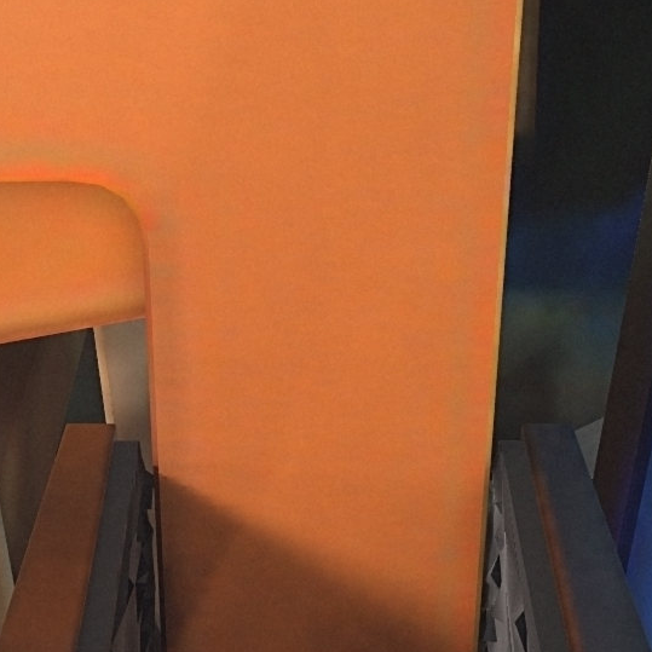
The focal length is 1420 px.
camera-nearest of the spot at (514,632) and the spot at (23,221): the spot at (514,632)
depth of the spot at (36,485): 417 mm
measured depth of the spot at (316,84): 101 mm
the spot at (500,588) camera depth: 109 mm
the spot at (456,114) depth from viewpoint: 102 mm
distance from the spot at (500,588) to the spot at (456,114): 36 mm
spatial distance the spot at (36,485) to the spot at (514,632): 334 mm
